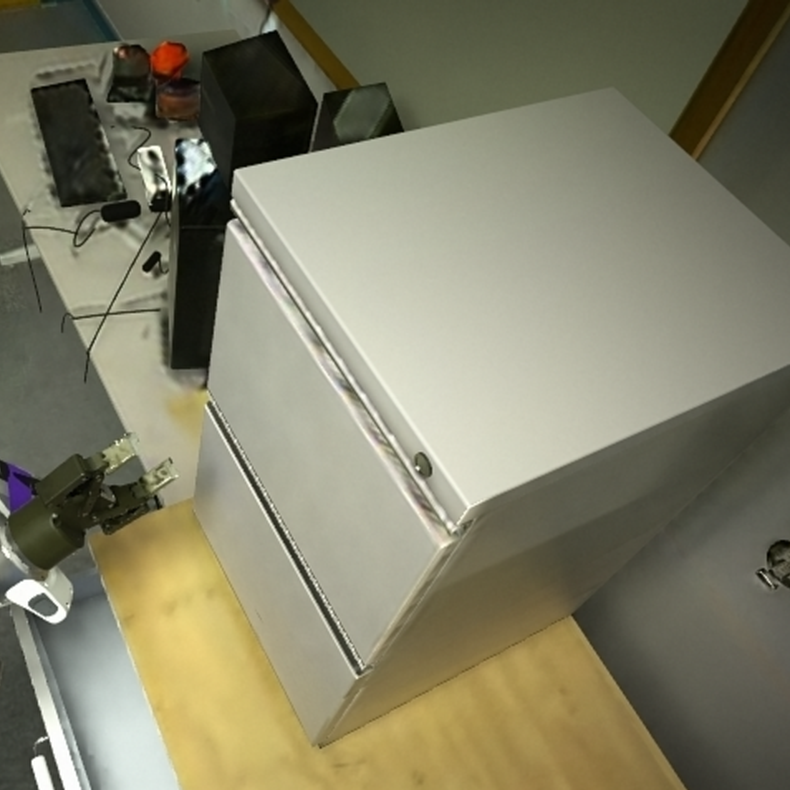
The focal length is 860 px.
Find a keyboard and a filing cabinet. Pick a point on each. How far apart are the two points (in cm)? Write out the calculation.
Keyboard: at (81, 154), depth: about 198.1 cm
Filing cabinet: at (376, 355), depth: about 66.9 cm
Offset in the image plane: about 76.4 cm
Depth offset = 198.1 - 66.9 = 131.2 cm
Straight-line distance = sqrt(offset in the image plane^2 + depth offset^2) = sqrt(76.4^2 + 131.2^2) = 151.8 cm
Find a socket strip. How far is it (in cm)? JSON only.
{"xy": [146, 163], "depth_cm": 197.7}
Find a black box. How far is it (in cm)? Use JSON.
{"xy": [244, 96], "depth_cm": 136.2}
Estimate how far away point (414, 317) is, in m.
0.699
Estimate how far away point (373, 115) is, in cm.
159.2
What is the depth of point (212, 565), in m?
1.279
